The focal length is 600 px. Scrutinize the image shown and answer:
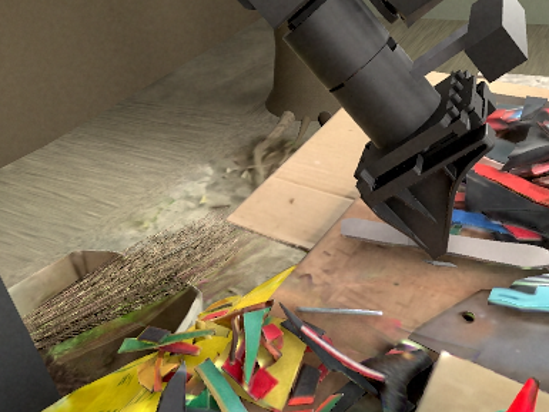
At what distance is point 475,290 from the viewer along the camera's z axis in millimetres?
447

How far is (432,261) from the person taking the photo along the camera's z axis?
1.549 feet

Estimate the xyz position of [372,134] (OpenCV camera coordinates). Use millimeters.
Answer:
(68, -50, 415)

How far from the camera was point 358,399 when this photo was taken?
378 mm

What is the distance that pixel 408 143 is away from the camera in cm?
39.5

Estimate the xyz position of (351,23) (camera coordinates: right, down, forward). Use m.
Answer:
(0.049, -0.116, 0.380)

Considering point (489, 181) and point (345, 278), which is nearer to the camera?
point (345, 278)

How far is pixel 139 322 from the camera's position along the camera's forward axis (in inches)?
60.32

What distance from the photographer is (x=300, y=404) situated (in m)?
0.38

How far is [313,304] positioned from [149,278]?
974 mm

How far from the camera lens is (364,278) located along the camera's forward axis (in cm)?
46.7

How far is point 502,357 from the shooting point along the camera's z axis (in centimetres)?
39.0

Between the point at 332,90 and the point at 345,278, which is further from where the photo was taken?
the point at 345,278

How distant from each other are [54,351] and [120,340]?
0.16 metres

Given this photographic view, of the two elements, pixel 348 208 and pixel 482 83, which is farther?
pixel 348 208

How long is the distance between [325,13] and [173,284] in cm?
107.9

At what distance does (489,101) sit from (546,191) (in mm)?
127
